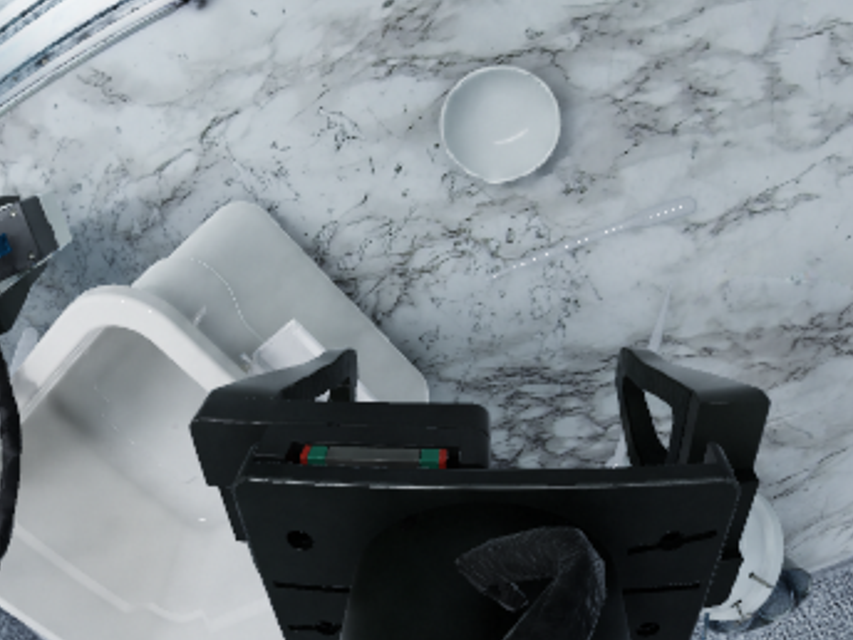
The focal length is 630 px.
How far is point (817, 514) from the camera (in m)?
0.553
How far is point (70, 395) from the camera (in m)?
0.426
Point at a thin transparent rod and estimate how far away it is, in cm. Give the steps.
Location: (683, 209)
Edge pixels: (518, 261), (696, 201)
Size in the image = sqrt((696 - 518)**2 + (261 - 201)**2) = 188 px
Actual size ~ 11.5 cm
Depth = focal length * actual size / size in the image = 630 * 11.5 / 188 = 38.5 cm
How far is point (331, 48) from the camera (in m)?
0.317
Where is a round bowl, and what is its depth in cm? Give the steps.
Location: (497, 142)
Edge pixels: (446, 150), (554, 96)
Size in the image = sqrt((554 - 446)**2 + (150 - 96)**2) = 121 px
Actual size ~ 6.5 cm
Depth = focal length * actual size / size in the image = 630 * 6.5 / 121 = 33.8 cm
